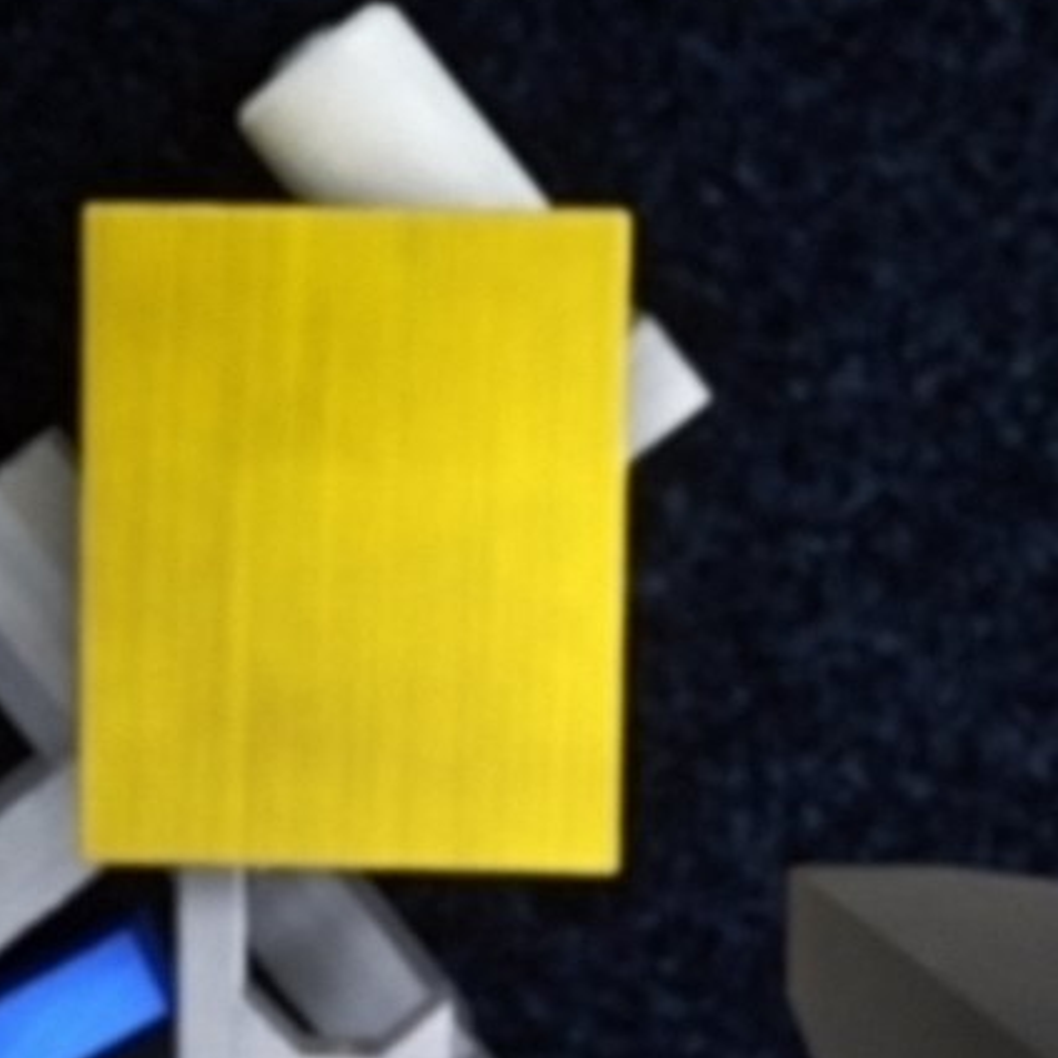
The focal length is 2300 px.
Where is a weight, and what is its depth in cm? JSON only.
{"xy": [321, 386], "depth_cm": 15.2}
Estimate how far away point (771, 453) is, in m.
0.190
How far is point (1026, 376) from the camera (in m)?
0.188
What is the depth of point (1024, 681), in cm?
19.1
